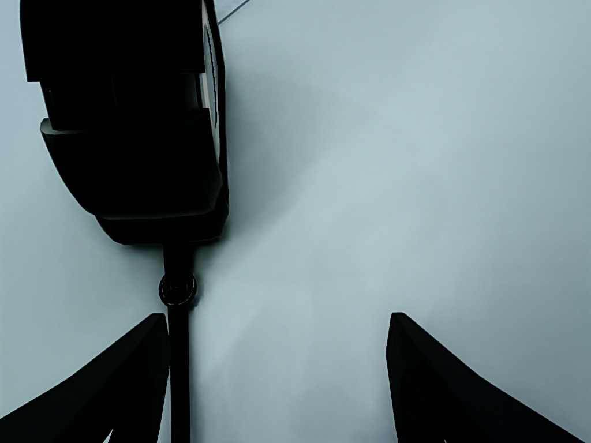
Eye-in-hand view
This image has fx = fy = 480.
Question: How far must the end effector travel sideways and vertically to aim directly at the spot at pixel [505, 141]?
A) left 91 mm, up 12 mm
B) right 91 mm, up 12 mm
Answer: B

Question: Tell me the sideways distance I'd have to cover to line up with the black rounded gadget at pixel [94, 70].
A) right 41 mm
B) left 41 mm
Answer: B

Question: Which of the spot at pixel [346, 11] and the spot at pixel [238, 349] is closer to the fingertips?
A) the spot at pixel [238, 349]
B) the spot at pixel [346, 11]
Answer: A

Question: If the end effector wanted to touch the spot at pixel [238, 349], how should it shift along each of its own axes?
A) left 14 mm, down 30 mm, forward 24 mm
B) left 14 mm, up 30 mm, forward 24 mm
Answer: A

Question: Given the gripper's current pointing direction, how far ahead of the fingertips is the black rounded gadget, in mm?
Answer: 23 mm

